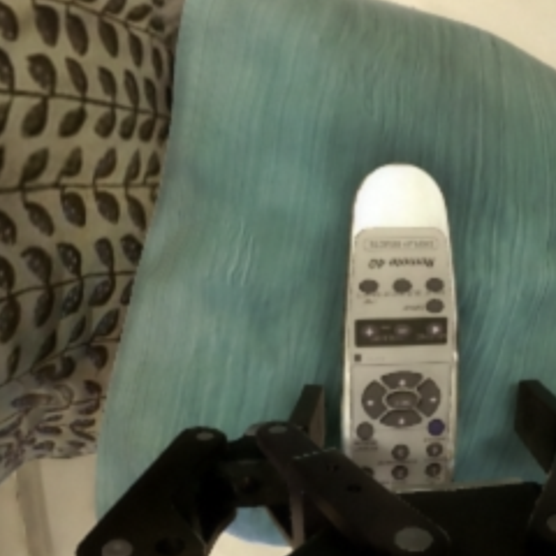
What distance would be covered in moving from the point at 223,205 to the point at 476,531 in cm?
15.9

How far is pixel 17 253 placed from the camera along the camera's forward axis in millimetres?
168

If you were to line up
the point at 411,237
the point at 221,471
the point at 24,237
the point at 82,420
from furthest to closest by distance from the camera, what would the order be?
the point at 82,420 > the point at 24,237 > the point at 411,237 > the point at 221,471

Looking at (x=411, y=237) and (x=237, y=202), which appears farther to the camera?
(x=237, y=202)

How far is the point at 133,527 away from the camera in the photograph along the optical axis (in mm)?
69

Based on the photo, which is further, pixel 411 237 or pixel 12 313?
pixel 12 313

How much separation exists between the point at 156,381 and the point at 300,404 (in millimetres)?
95

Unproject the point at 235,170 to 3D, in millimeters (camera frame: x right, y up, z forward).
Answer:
(-19, 46, 185)

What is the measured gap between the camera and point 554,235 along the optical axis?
151mm

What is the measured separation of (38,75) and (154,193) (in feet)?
0.33

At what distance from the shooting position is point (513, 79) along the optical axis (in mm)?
166

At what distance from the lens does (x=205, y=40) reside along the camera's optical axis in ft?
0.67

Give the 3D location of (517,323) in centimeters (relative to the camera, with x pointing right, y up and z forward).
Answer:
(9.5, -1.9, 15.5)

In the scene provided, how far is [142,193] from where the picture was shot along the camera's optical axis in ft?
0.77

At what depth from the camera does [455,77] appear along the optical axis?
161 millimetres

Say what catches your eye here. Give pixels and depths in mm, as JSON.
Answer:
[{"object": "grey remote", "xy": [408, 406], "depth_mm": 153}]

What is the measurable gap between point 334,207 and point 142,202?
120mm

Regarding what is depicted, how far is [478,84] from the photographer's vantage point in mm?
161
